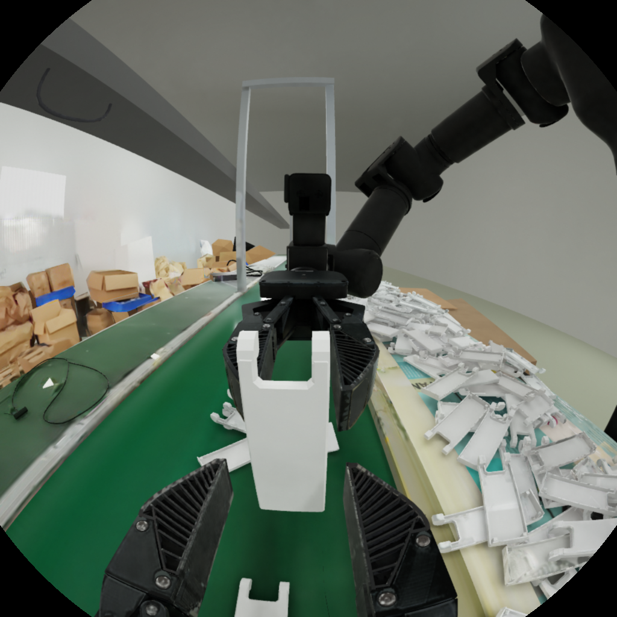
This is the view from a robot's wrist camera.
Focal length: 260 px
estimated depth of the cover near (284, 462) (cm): 11
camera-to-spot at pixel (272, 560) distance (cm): 14
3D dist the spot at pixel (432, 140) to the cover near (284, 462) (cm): 53
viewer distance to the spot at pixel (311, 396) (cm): 10
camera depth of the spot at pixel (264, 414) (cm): 10
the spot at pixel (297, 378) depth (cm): 47
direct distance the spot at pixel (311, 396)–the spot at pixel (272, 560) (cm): 19
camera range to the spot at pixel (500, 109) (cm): 24
